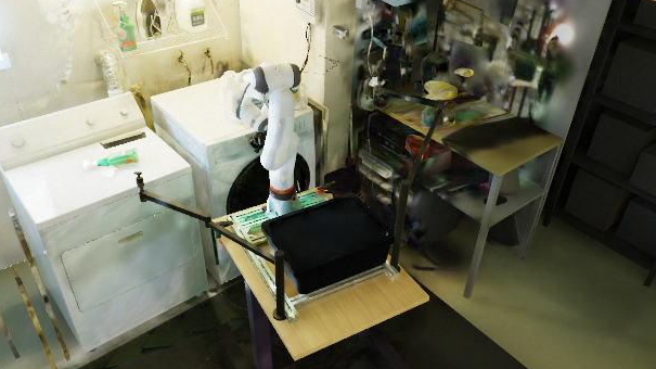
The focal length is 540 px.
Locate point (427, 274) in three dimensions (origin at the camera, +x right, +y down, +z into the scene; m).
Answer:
(0.642, 0.575, 3.490)

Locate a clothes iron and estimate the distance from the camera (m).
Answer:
(145,15), 3.054 m

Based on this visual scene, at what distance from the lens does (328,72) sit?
10.181 ft

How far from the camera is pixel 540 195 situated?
3312 mm

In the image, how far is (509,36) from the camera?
123.03 inches

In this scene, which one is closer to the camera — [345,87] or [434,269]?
[345,87]

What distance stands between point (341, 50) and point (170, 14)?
108.7 centimetres

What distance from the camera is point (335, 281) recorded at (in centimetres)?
222.2

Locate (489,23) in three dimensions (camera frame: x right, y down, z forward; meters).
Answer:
(0.954, -0.950, 3.197)

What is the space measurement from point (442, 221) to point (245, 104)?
67.62 inches

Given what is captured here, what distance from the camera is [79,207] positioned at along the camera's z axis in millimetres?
2454

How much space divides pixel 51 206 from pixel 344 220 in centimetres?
131.5

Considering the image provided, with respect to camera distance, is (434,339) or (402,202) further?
(434,339)

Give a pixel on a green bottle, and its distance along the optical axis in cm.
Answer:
(126, 45), 296.5 cm

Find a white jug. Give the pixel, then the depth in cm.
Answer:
(189, 12), 316.3 cm

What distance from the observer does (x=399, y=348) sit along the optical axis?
9.855 feet

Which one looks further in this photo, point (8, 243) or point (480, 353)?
point (8, 243)

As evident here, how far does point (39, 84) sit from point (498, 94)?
104.55 inches

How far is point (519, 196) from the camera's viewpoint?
320.6 centimetres

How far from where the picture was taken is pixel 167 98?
3.146m

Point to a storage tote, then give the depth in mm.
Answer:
[316, 245], 2210 mm
